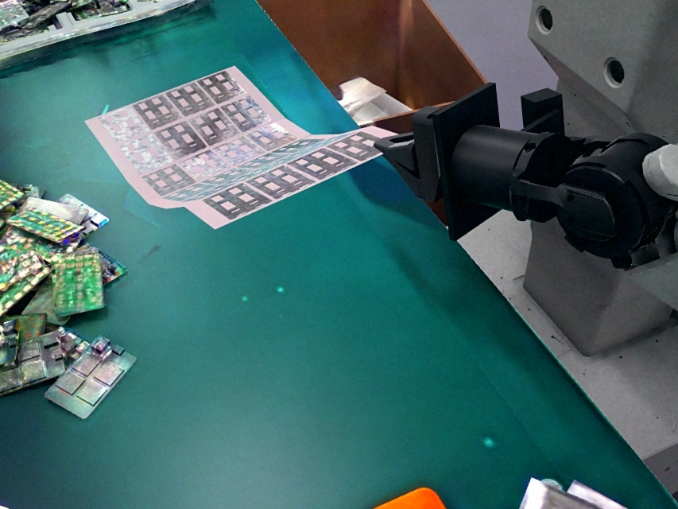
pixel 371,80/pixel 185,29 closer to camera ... pixel 185,29
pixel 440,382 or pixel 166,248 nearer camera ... pixel 440,382
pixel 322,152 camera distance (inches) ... 27
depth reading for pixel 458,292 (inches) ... 27
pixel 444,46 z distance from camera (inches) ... 63
